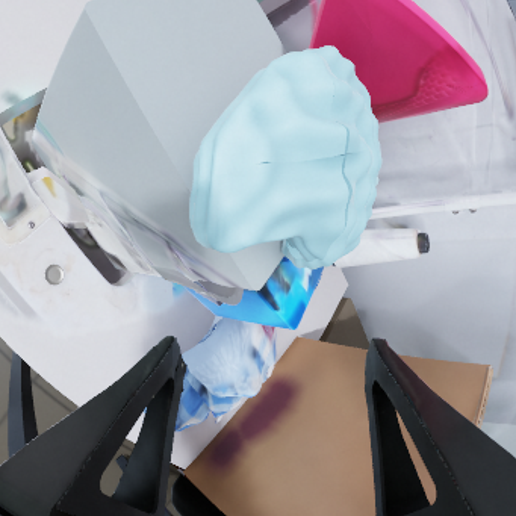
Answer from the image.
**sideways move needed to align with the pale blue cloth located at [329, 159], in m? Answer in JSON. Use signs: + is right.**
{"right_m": 0.027}

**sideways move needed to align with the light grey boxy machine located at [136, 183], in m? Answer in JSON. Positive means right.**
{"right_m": -0.101}

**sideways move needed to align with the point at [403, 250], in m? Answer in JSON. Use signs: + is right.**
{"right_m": 0.209}

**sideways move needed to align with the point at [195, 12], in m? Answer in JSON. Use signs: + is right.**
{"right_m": -0.061}

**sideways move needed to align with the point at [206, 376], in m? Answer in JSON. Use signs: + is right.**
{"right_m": -0.083}

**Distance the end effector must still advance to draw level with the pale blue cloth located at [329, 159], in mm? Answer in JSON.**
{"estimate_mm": 88}

